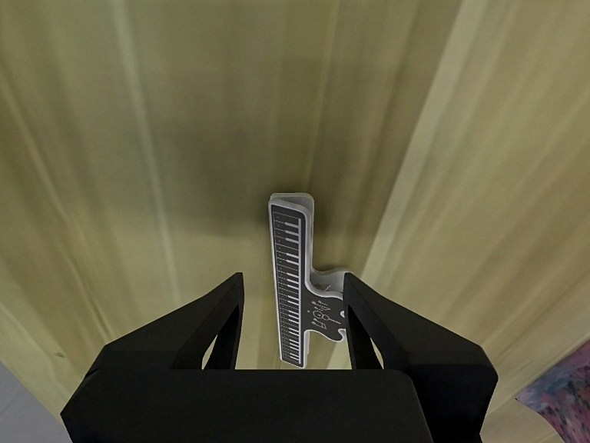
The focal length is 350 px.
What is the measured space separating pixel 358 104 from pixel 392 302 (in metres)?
0.072

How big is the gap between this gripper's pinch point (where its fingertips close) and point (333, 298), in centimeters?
3.5

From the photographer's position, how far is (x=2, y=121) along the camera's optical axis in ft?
0.446

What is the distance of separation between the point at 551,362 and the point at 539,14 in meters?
0.264

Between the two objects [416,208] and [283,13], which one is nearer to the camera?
[283,13]

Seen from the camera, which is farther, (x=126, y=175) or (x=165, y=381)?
(x=126, y=175)

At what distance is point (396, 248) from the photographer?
184 mm

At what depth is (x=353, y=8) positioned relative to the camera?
111 millimetres

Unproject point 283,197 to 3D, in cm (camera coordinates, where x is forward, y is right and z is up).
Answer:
(15.7, -0.5, 1.1)

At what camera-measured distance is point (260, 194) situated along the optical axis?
16.0cm

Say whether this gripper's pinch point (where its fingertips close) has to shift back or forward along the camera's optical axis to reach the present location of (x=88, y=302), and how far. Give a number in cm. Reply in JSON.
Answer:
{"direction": "forward", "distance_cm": 6.1}

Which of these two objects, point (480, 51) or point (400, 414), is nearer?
point (400, 414)

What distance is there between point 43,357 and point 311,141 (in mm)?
266

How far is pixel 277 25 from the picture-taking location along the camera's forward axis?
0.114 metres

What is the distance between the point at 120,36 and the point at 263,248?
0.109 m

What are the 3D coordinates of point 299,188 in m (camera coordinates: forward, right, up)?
(0.158, 0.002, 0.015)

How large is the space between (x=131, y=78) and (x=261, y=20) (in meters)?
0.050

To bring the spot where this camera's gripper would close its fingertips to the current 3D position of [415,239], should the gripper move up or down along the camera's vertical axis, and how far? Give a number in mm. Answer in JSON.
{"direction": "up", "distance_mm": 19}

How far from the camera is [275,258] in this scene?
0.180 meters

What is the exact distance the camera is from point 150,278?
0.201 metres

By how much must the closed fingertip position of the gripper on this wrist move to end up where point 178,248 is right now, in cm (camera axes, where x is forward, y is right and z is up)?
(2.8, -6.0, 1.4)

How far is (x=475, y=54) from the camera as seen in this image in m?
0.120

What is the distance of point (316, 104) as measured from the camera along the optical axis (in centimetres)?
13.2

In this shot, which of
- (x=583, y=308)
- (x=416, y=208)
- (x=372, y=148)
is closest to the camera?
(x=372, y=148)

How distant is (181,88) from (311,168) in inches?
2.32

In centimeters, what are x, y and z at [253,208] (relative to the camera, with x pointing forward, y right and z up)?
(16.6, -1.9, 0.6)

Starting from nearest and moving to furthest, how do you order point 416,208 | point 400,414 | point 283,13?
point 400,414
point 283,13
point 416,208
